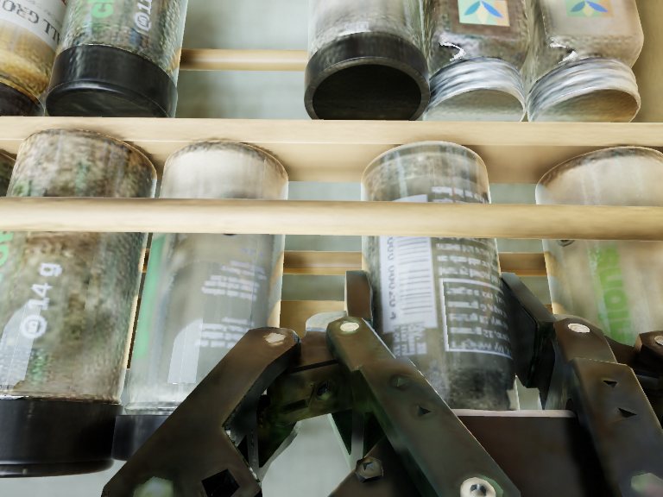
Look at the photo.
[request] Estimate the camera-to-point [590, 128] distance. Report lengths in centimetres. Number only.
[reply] 17.2
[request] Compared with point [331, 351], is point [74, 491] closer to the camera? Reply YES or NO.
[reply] NO
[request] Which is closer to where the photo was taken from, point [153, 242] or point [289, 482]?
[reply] point [153, 242]
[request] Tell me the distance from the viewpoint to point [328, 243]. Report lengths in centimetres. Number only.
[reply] 23.4
